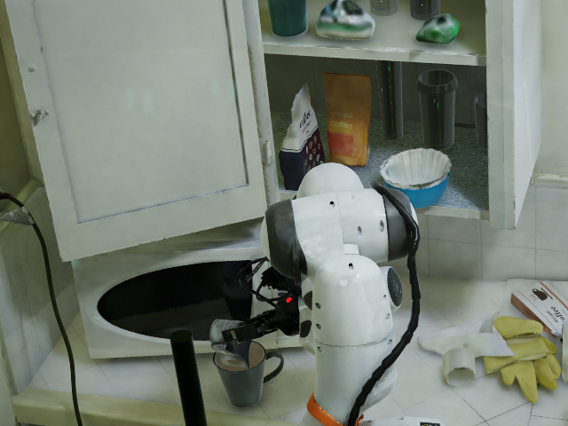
Q: How far from the camera would you say the orange coffee bag located at (342, 114) is? Reply in plain English.
A: Depth: 8.5 feet.
Q: Distance of the spot at pixel (416, 276) from the lens? Reply in plain English.
A: The spot at pixel (416, 276) sits about 6.3 feet away.
Q: depth of the spot at pixel (554, 325)
Reply in plain English.
A: About 9.0 feet.
